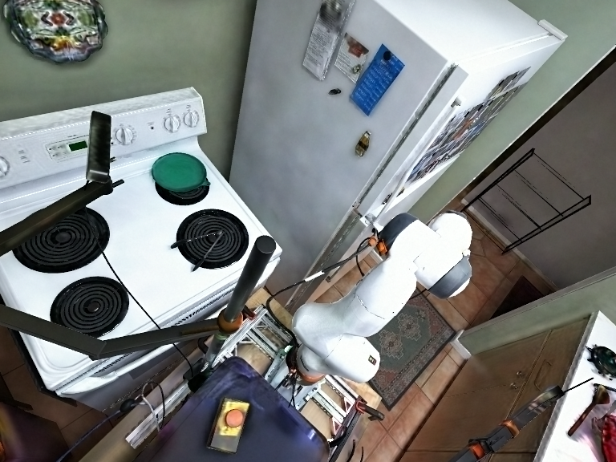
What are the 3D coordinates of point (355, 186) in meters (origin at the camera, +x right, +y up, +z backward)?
(0.161, 0.150, -1.095)

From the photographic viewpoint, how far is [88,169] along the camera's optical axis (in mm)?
576

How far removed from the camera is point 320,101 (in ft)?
3.449

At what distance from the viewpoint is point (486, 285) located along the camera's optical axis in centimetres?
266.5

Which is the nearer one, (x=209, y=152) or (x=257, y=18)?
(x=257, y=18)

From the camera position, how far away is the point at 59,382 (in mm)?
799

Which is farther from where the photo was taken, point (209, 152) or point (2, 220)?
point (209, 152)

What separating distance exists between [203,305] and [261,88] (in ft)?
2.711

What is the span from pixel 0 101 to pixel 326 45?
0.907 m

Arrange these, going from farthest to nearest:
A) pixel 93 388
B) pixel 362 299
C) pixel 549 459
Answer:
pixel 549 459 → pixel 93 388 → pixel 362 299

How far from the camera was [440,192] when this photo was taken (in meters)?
1.835

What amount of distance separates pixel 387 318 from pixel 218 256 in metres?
0.628

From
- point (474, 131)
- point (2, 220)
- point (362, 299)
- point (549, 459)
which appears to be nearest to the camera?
point (362, 299)

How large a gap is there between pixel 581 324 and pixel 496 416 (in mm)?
616

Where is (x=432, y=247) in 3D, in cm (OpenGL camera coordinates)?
(26.6, -3.5, -69.0)

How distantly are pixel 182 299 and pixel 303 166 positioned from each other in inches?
25.34

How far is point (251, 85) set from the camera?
128.0 cm

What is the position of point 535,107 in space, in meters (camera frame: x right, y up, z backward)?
(0.954, 0.516, -1.360)

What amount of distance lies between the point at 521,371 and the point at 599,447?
40.6 cm

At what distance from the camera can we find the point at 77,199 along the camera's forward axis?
0.653m

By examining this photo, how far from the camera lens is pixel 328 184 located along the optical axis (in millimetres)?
1191

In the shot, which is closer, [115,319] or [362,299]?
[362,299]

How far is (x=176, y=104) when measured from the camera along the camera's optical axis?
1.113 m
